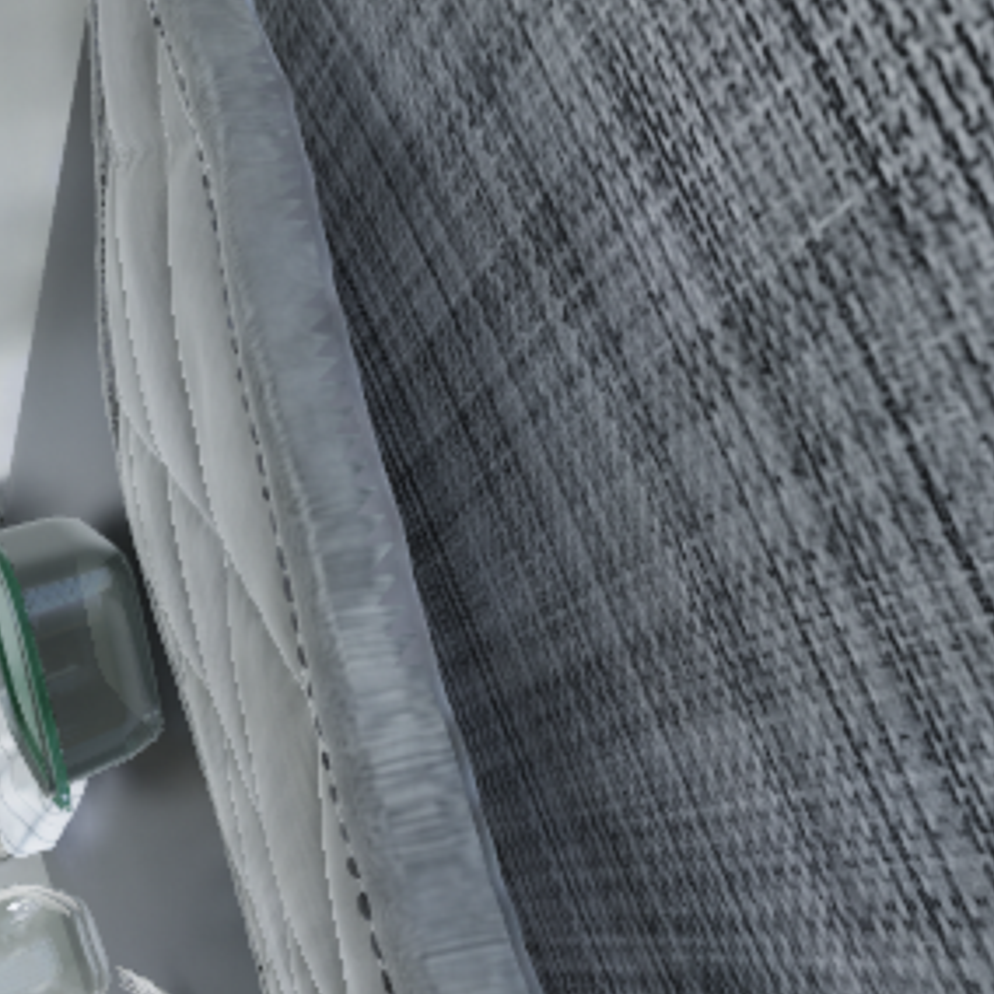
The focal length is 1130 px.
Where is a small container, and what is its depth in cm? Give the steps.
Position in the image: (61, 558)
Endpoints: (53, 518), (125, 758)
Span in the image = sqrt((125 - 53)^2 + (758 - 518)^2) = 251 px
Actual span: about 8.4 cm
Distance = focal length * actual span / span in the image = 1130 * 8.4 / 251 = 37.8 cm
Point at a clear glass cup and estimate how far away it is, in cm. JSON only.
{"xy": [5, 946], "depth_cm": 58.2}
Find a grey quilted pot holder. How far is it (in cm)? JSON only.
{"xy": [243, 460], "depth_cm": 11.0}
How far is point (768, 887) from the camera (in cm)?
13.4
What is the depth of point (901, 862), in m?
0.115
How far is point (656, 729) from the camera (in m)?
0.145
